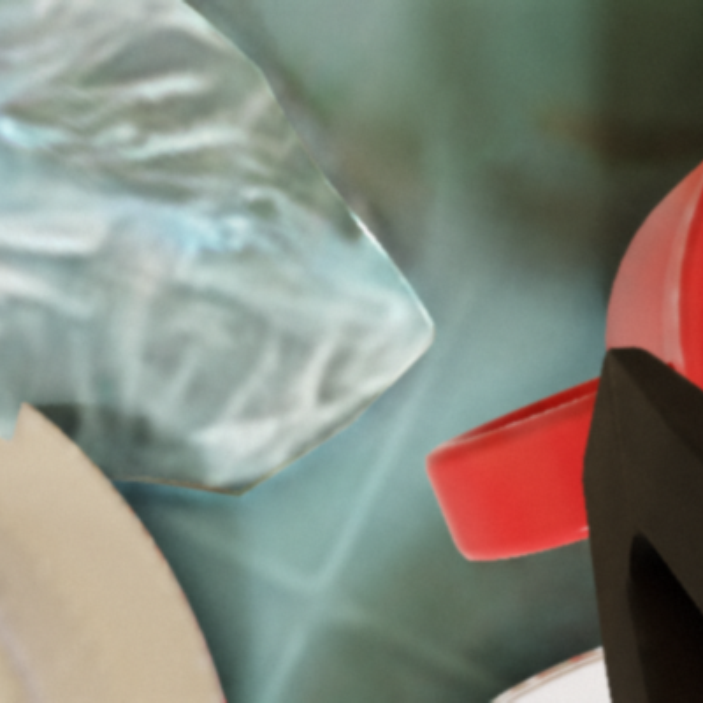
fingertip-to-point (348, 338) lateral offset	15 mm right
